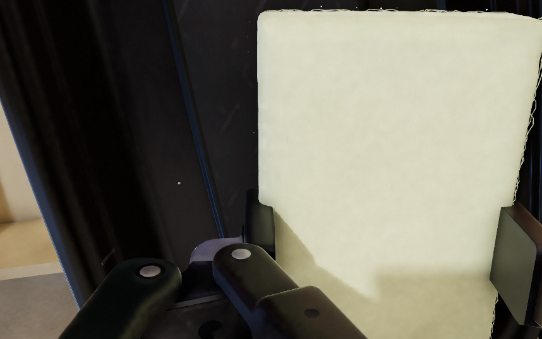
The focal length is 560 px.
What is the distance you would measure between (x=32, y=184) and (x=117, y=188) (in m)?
0.035

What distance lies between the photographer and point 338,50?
132 millimetres

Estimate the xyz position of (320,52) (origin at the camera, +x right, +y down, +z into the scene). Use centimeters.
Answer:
(1.2, -2.8, 13.2)

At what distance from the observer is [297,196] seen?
0.476 feet

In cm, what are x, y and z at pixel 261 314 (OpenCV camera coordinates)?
(-0.2, 2.4, 9.5)

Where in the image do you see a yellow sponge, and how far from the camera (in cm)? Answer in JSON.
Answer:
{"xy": [424, 134], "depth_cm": 13.9}

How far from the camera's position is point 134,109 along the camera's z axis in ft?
0.646

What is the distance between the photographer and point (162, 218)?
213 mm

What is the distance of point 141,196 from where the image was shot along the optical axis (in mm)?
207

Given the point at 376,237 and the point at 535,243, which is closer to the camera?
the point at 535,243

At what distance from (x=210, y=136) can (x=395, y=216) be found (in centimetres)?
7.9

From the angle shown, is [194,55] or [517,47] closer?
[517,47]

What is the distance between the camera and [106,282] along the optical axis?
108 mm

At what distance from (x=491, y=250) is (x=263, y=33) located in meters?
0.083

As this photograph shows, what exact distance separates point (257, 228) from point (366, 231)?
32mm

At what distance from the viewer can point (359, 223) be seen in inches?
5.83

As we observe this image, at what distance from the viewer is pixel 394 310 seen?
158 mm

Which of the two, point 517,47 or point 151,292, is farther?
point 517,47
